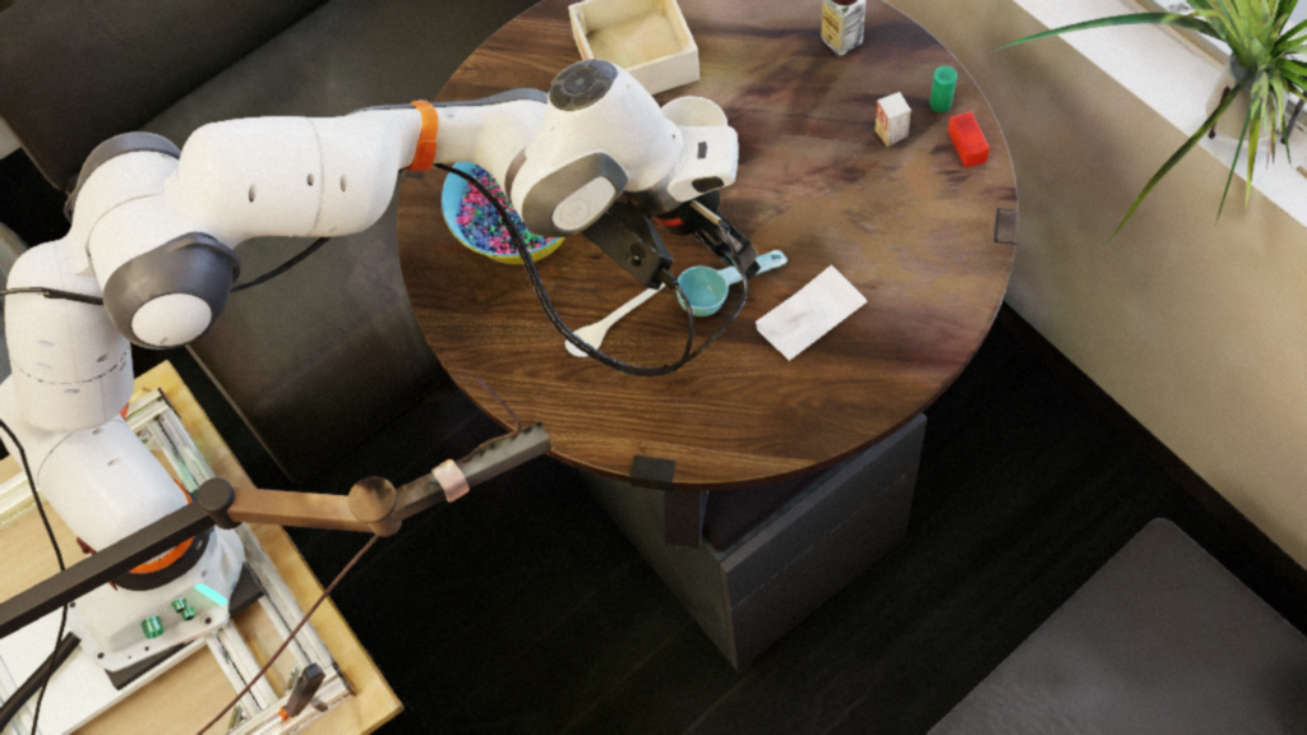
Would a ruler show the white paper towel at (839,296) as wider than 3.7 centimetres?
Yes

How far is the potted green plant at (1257,93) to the white paper towel at (839,296)?
62 centimetres

Estimate how far from the lens the red block at (968,139) is.
190 centimetres

Tell me the actual length of the white paper towel at (839,296).
12 centimetres

